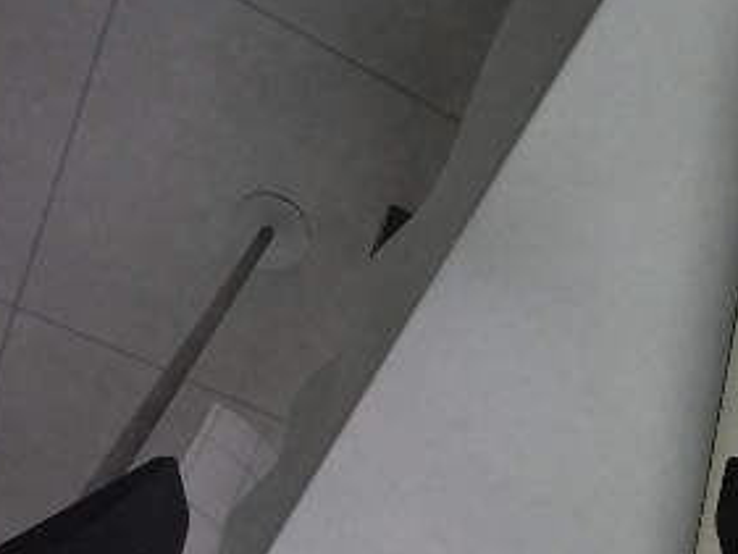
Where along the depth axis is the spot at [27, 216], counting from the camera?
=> It's about 114 cm away.
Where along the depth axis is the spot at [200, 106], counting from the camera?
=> It's about 103 cm away.
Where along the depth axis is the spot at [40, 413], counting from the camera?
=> It's about 131 cm away.
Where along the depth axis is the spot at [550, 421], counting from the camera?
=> It's about 30 cm away.
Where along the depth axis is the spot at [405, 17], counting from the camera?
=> It's about 94 cm away.
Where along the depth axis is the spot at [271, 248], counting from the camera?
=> It's about 110 cm away.
